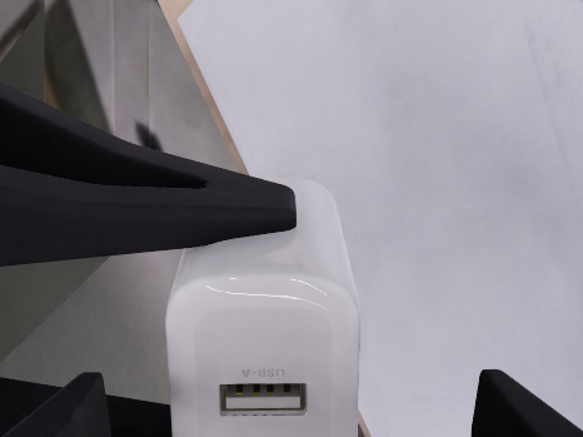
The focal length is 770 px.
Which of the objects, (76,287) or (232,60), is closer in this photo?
(232,60)

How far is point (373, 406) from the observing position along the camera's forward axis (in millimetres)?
281

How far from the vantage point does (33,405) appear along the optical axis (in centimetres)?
16.6

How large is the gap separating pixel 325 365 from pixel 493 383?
0.02 m

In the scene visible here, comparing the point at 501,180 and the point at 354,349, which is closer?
the point at 354,349

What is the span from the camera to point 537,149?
0.25m

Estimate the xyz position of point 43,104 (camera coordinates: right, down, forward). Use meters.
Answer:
(-0.047, -0.021, 0.145)

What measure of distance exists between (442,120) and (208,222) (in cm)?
17.5

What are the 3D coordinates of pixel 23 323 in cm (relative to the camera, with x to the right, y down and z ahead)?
(-54.9, 21.5, 158.4)

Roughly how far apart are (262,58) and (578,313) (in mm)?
169

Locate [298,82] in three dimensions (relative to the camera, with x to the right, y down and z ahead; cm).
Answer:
(0.3, -5.6, 31.8)

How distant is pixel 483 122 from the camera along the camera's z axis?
0.869 ft

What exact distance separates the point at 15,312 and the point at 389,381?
1465mm

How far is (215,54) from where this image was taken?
1.147 feet

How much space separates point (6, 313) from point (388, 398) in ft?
4.90

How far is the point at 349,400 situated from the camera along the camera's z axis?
113mm

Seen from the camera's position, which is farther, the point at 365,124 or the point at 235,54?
the point at 235,54

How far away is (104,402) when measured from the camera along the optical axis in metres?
0.11

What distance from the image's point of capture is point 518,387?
105 millimetres

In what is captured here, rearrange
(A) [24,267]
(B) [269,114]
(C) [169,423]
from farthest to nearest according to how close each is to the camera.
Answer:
1. (A) [24,267]
2. (B) [269,114]
3. (C) [169,423]

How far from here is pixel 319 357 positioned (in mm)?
110

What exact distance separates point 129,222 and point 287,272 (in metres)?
0.02

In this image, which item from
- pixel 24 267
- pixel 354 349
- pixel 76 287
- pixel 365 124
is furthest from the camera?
pixel 24 267
